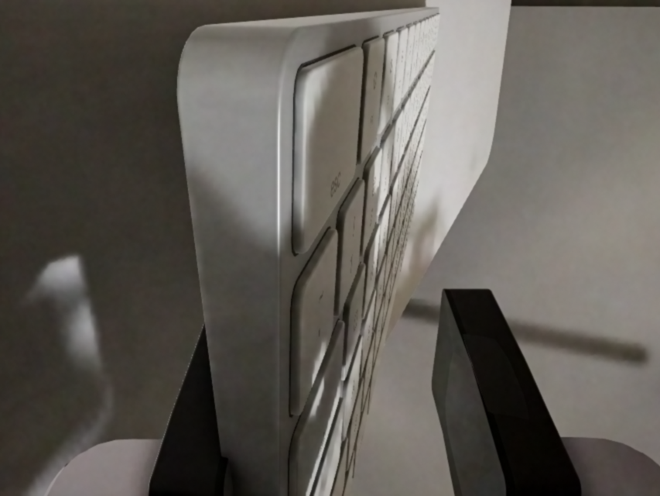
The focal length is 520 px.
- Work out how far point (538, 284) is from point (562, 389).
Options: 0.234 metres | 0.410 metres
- 0.234 metres
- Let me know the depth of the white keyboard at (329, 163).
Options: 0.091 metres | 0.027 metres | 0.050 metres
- 0.050 metres
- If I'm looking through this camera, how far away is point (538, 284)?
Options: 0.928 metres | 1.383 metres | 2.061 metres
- 0.928 metres
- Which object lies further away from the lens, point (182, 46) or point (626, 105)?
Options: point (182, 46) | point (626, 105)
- point (626, 105)
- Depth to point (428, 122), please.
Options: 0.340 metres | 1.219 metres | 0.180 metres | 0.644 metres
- 0.340 metres
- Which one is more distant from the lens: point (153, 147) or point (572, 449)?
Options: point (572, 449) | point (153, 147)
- point (153, 147)
